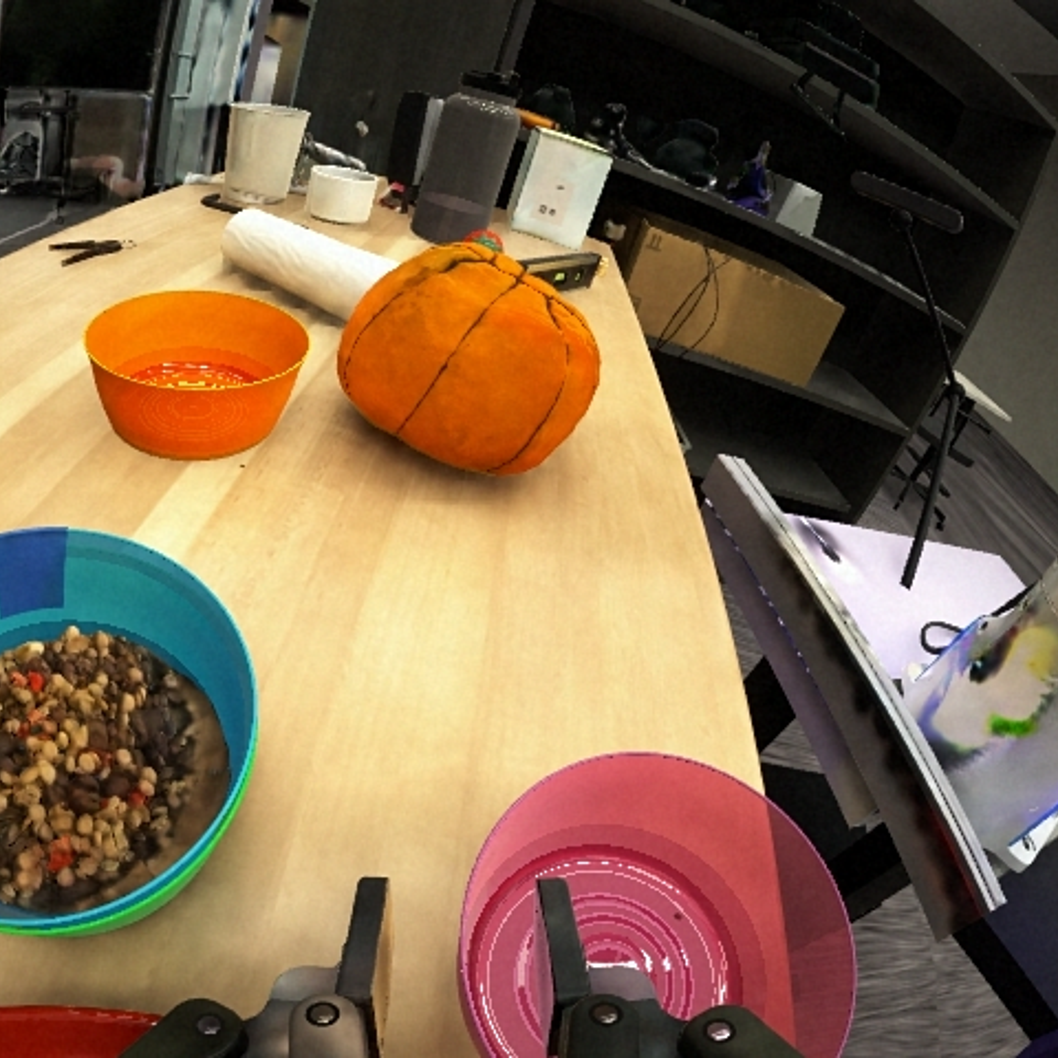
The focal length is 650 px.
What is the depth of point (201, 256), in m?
0.514
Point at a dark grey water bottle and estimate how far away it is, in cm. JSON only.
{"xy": [448, 184], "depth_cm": 66.2}
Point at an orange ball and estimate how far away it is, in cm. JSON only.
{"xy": [437, 333], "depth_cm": 29.4}
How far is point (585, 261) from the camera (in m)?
0.682
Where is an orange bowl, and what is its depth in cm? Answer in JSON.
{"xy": [175, 391], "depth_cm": 26.0}
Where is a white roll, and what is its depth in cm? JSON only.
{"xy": [300, 270], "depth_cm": 44.9}
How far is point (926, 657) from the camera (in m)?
0.492
